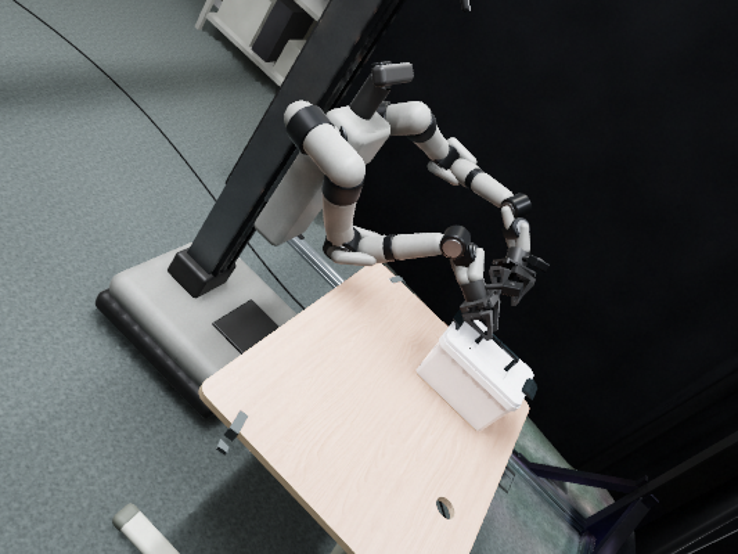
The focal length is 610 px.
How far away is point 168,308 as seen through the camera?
1.72m

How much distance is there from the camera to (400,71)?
4.583 feet

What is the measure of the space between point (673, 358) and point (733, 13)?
1.10 m

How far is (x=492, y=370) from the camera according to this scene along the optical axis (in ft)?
4.78

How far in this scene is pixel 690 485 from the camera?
85.39 inches

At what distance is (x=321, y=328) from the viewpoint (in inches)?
56.41

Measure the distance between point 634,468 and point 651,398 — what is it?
1.172 feet

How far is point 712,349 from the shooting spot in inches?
82.72

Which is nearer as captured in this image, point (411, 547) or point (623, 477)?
point (411, 547)

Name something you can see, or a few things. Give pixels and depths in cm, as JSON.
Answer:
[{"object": "white box lid", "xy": [503, 380], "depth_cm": 145.6}, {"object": "white plastic box", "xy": [457, 389], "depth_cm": 148.5}]

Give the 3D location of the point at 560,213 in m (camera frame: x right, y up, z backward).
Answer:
(0.687, 0.227, -2.241)

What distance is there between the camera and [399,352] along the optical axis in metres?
1.55

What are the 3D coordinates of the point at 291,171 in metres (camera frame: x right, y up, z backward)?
(-0.192, 0.262, -1.503)

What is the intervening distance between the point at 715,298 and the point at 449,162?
1.02 metres

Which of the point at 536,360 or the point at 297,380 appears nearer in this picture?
the point at 297,380

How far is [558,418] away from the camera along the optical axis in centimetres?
246.6

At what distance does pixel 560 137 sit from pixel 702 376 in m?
0.95

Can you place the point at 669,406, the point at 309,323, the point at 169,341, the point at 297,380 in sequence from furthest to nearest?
the point at 669,406
the point at 169,341
the point at 309,323
the point at 297,380
